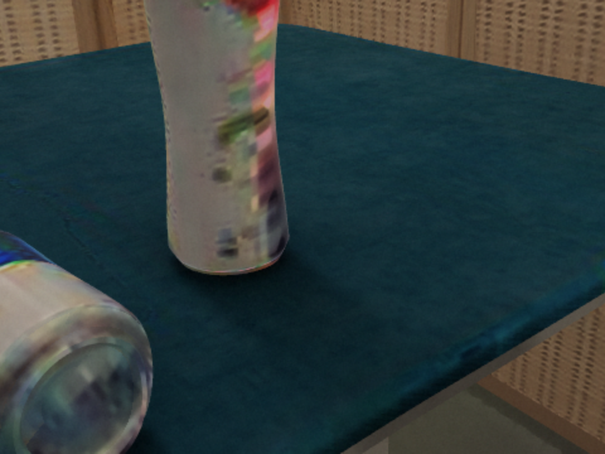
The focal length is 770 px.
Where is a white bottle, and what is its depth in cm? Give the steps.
Position in the image: (233, 173)
Endpoints: (165, 138), (275, 134)
Apparent span = √((275 − 165)² + (138 − 134)²) = 110 px
Real span ≈ 5.6 cm
Distance = focal length × real span ÷ apparent span = 770 × 5.6 ÷ 110 = 39.2 cm
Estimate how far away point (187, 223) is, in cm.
39.7
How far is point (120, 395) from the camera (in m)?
0.27
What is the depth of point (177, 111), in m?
0.38
